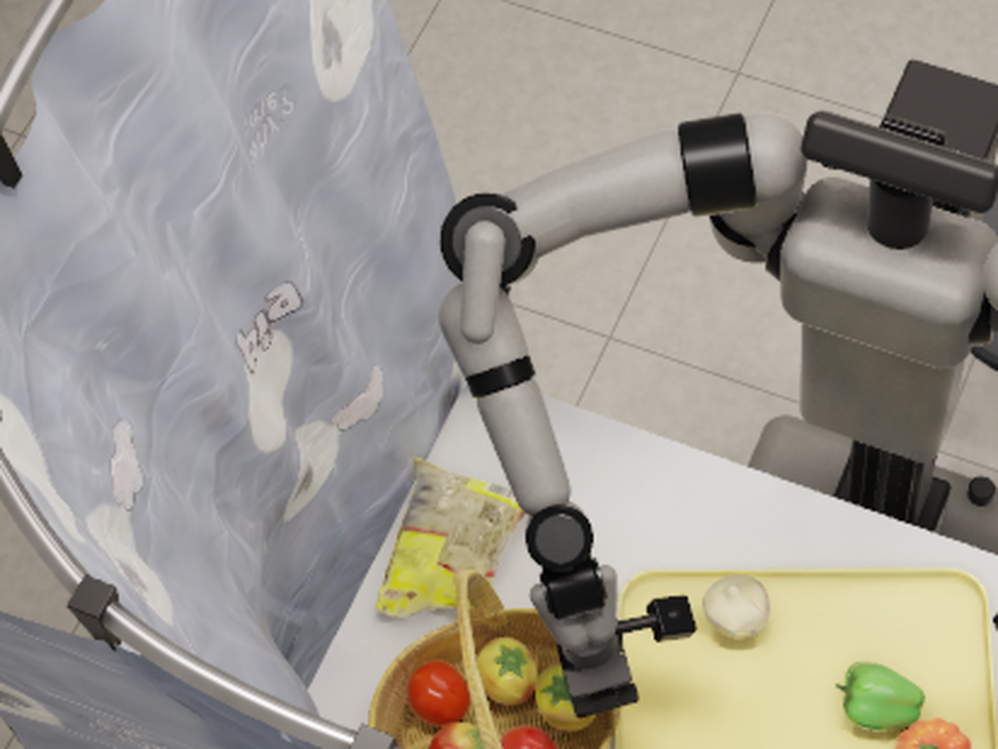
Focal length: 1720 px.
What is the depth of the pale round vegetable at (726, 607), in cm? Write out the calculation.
Physical size ≈ 7.6 cm
Endpoints: (703, 607), (770, 607)
Size in the image = 770 − 703 = 67 px
Depth = focal length × physical size ÷ size in the image = 1720 × 7.6 ÷ 67 = 195.1 cm
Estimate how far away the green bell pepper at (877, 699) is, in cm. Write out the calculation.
Physical size ≈ 8.8 cm
Endpoints: (845, 683), (917, 719)
Size in the image = √((917 − 845)² + (719 − 683)²) = 80 px
Depth = focal length × physical size ÷ size in the image = 1720 × 8.8 ÷ 80 = 189.2 cm
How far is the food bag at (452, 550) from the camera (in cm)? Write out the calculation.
Physical size ≈ 16.1 cm
Endpoints: (437, 608), (472, 477)
Size in the image = √((472 − 437)² + (608 − 477)²) = 136 px
Depth = focal length × physical size ÷ size in the image = 1720 × 16.1 ÷ 136 = 203.6 cm
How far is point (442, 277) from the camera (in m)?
1.98
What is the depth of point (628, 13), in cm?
327.7
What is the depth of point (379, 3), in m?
1.66
